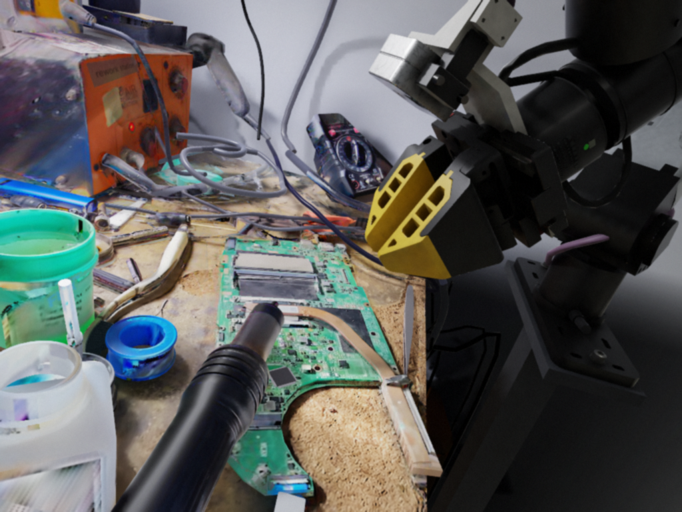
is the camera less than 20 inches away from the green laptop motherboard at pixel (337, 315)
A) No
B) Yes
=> B
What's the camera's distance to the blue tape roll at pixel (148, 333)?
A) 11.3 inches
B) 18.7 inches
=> A
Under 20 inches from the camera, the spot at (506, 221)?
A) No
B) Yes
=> B
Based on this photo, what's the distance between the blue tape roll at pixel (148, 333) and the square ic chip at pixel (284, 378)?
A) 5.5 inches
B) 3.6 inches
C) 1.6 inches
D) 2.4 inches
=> B
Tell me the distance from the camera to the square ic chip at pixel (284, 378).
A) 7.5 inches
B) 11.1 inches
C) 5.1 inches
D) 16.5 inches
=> B
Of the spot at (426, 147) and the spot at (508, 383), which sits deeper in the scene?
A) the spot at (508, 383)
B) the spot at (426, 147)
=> A
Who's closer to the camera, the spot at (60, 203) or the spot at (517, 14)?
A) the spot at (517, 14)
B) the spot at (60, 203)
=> A
